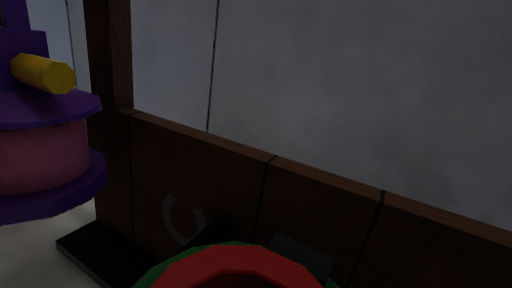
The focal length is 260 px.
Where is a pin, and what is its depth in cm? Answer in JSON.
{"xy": [51, 82], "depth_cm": 14.1}
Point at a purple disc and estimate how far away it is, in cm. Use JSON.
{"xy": [20, 205], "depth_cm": 15.9}
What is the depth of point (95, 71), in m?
0.225
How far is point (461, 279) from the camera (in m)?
0.124
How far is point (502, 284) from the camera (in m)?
0.116
